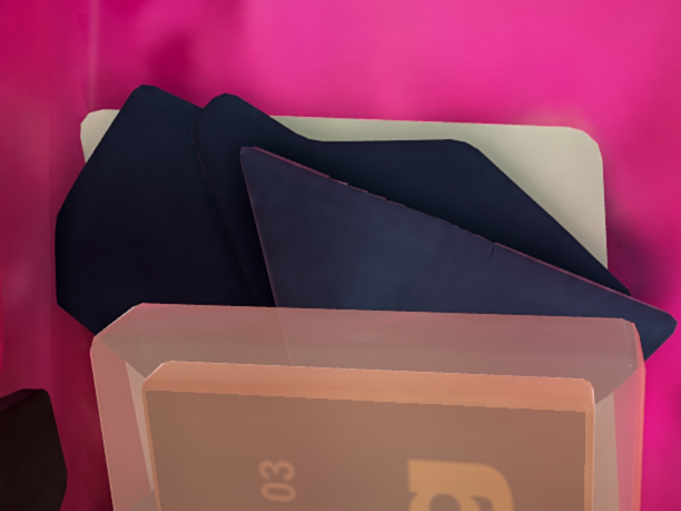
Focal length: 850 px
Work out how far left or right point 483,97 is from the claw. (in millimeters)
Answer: right 14 mm
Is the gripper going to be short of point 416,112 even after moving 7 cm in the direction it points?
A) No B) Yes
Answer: A
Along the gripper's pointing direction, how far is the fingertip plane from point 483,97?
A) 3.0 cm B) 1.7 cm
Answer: A
